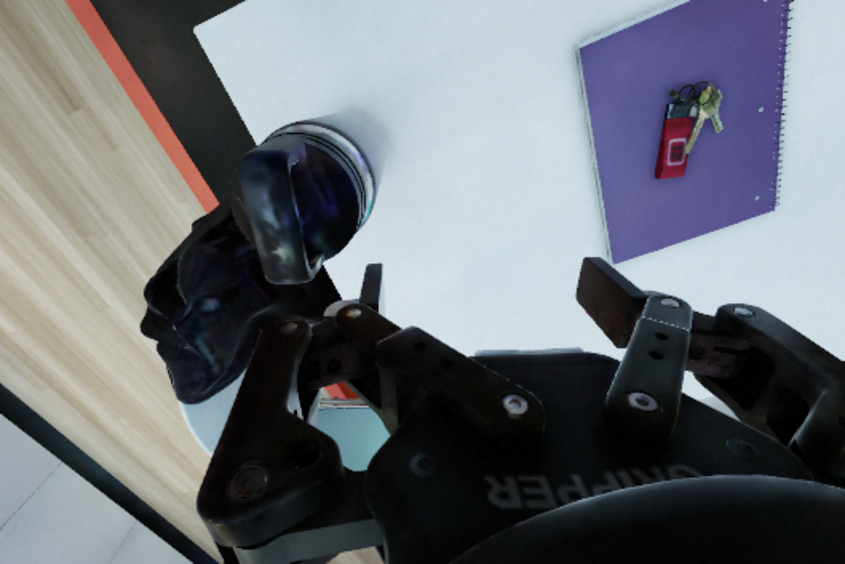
Prompt: How far left or right of the fingertips is the keys near x=710, y=101? Round it. Write numbers in words.
Response: Right thirty centimetres

Prompt: Which side would I find the spiral notebook near x=670, y=45 on relative to my fingers, left or right?
Response: Right

Prompt: how much left or right till im lined up with the water bottle near x=360, y=154
Round it. Write numbers in words.
Response: Left six centimetres

Prompt: If I want the fingers aimed exactly at the surface at x=676, y=5, how do I shift them without going forward? Round it. Write numbers in words.
Response: Right twenty-four centimetres, up fifteen centimetres

